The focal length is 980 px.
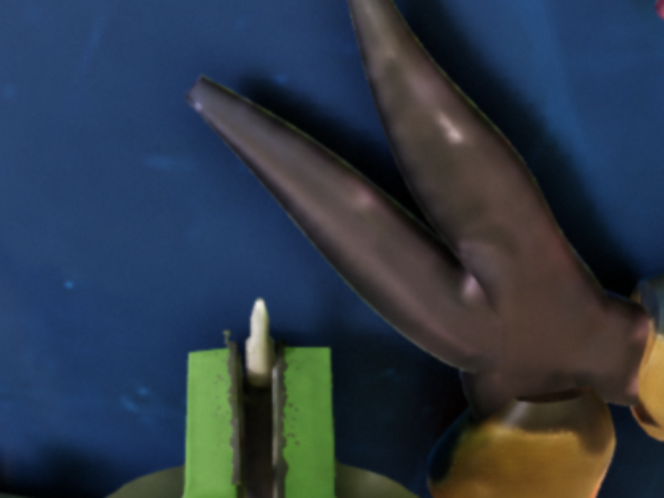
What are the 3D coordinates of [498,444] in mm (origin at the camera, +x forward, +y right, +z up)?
(160, 26, -31)

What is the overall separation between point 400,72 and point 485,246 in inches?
1.17

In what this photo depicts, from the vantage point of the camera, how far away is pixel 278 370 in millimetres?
149

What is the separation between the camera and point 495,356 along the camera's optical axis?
15.4 cm

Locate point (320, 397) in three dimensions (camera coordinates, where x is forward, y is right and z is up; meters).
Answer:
(0.145, -0.002, -0.022)

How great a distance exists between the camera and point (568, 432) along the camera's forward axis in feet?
0.521

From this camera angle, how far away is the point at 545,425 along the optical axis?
15.8 centimetres

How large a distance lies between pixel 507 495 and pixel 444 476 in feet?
0.034

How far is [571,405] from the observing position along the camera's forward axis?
0.157 metres

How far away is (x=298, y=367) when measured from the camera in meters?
0.151

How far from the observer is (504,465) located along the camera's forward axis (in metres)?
0.161

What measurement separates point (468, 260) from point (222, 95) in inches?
1.72

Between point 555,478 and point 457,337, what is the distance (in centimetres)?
3.0

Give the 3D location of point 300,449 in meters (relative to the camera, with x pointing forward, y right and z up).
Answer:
(0.135, -0.004, -0.027)

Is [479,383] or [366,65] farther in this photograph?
[479,383]

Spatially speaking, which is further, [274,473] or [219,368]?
[219,368]

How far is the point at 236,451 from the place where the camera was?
13.1 cm

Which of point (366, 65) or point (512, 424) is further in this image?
point (512, 424)

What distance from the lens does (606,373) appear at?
0.158m

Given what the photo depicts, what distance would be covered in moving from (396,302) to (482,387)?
0.070ft
